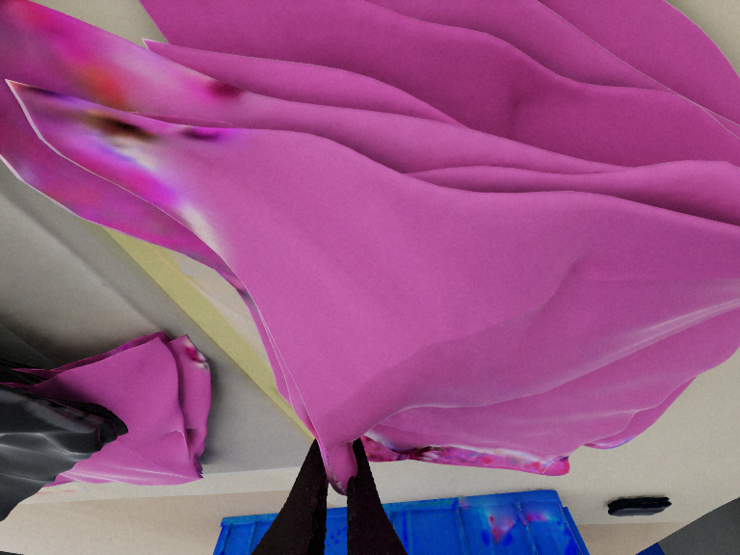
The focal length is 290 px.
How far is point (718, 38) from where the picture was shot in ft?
0.27

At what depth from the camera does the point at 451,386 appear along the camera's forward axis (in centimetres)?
9.3

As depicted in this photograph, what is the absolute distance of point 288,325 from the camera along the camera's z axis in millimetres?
70

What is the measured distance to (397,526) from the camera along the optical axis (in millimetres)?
366

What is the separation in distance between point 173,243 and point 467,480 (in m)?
0.38

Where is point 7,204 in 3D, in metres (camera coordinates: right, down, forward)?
(-0.147, -0.029, 0.105)

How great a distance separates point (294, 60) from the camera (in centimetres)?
7.3

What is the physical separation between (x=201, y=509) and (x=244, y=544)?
0.276ft

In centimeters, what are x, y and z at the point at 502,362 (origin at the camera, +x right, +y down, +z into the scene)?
(3.8, 2.5, 8.7)

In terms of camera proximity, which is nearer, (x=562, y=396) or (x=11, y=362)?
(x=562, y=396)

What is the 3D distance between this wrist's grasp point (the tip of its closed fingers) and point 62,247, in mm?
148

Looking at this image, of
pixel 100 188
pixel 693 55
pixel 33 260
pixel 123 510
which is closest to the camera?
pixel 100 188

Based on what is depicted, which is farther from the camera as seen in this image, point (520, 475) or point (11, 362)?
point (520, 475)

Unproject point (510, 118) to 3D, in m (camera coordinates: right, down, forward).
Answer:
(0.039, -0.045, 0.084)

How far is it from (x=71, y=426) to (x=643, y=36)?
285mm

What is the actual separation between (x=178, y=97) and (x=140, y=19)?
0.05m

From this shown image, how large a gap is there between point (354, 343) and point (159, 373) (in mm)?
161

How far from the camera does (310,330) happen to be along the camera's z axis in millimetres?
71

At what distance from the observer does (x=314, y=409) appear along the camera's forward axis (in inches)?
3.00

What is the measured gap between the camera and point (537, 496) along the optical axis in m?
0.34

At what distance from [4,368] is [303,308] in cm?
22.1

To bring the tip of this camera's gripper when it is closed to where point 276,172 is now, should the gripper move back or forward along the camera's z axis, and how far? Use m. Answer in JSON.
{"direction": "back", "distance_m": 0.057}

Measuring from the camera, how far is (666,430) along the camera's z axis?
9.45 inches

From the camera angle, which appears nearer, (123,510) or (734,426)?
(734,426)

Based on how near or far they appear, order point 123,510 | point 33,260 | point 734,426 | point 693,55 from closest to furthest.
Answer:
point 693,55 < point 33,260 < point 734,426 < point 123,510

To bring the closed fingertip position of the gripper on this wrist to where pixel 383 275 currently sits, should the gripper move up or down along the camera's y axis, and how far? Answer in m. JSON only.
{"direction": "up", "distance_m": 0.064}

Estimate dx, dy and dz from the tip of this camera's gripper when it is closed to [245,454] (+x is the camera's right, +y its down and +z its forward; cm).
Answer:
(-11.4, 11.3, 16.6)
